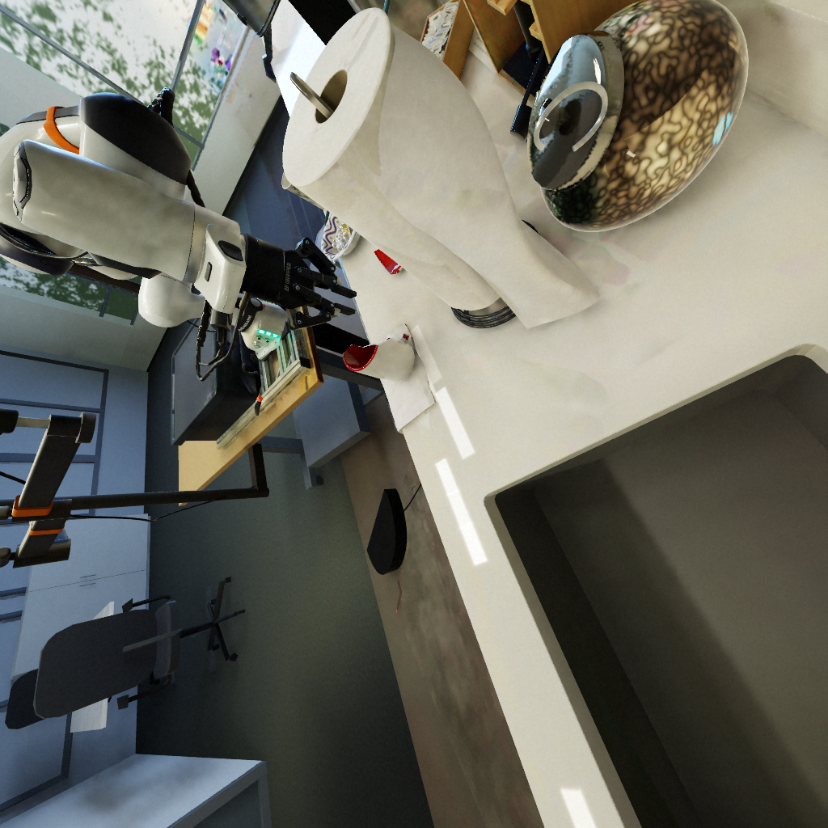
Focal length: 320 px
Between the paper towel roll and the broken white mug at (377, 359), which is nearer the lens? Answer: the paper towel roll
Roughly how long would you say the paper towel roll is? Answer: 375 mm
camera to the folded paper towel sheet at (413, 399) distance pls Answer: 593 mm
